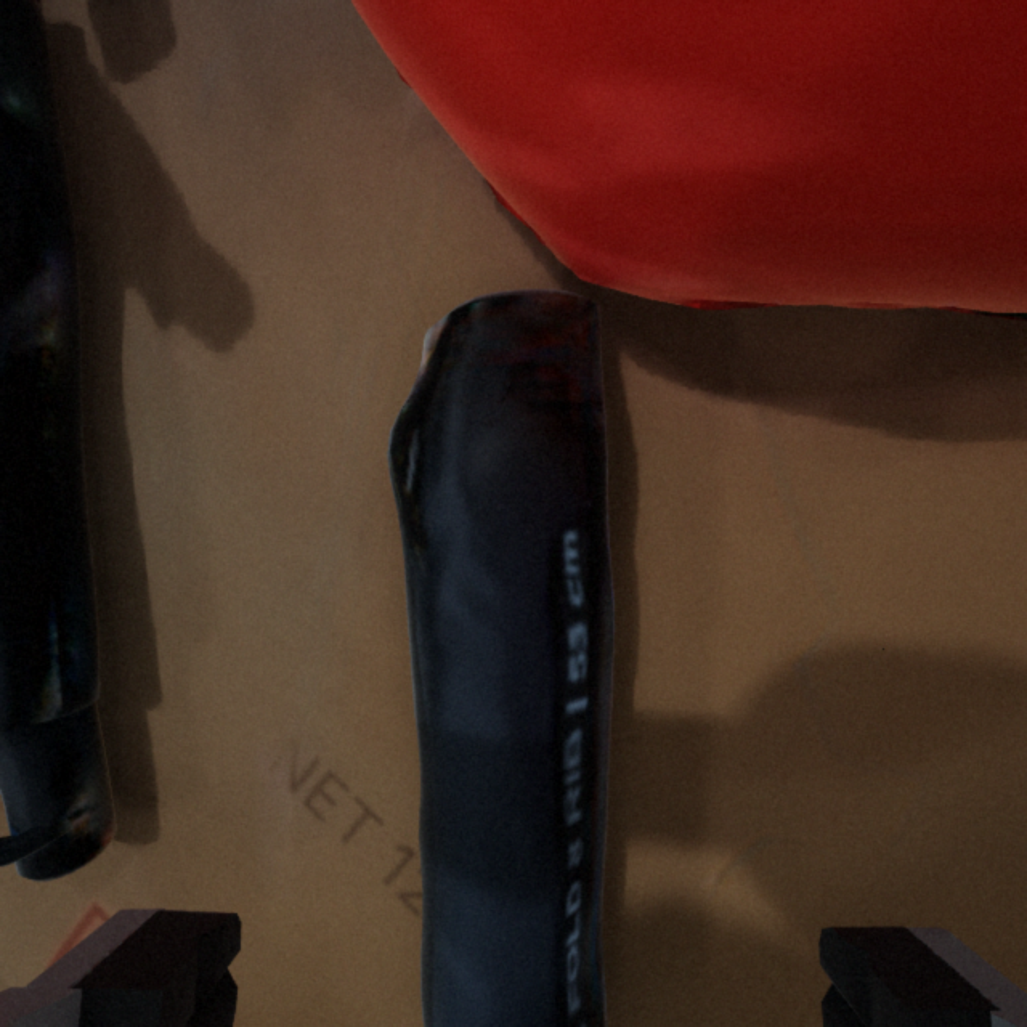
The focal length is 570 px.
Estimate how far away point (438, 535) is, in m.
0.136
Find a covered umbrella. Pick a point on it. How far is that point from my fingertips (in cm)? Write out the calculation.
Where the fingertips would meet: pixel (528, 969), depth ≈ 7.6 cm
Covered umbrella: pixel (522, 756), depth ≈ 14.0 cm
Forward = object depth - fingertip depth = 14.0 - 7.6 = 6.4 cm
Right of the fingertips ≈ 0.0 cm
Down from the fingertips ≈ -0.1 cm
Total distance = √(forward² + right² + down²) = √(6.4² + 0.0² + (-0.1)²) = 6.4 cm
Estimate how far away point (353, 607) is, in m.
0.200
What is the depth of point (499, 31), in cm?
7.7
